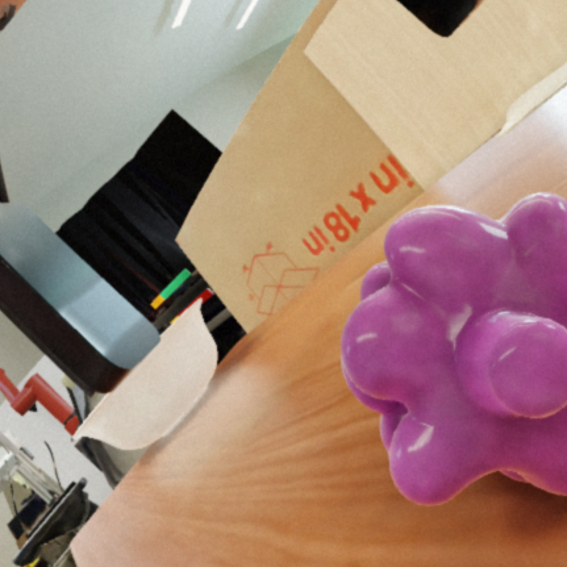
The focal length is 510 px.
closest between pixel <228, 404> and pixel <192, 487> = pixel <192, 487>
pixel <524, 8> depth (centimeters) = 24.9
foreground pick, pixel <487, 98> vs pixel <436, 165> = pixel <487, 98>
